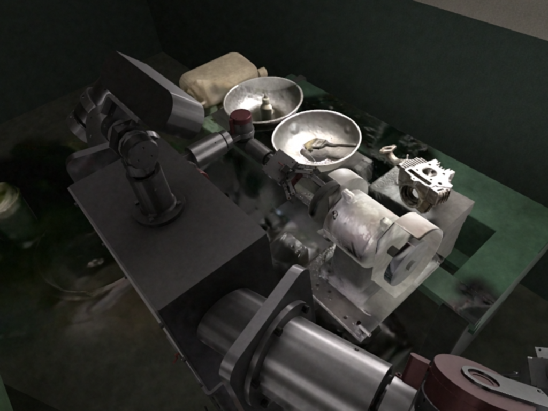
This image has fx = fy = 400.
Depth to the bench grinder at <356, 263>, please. Approx. 1.02 meters.
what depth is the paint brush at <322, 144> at Approx. 1.48 meters.
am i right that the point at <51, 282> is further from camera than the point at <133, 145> Yes.
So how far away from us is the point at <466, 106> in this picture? Approx. 1.80 meters.
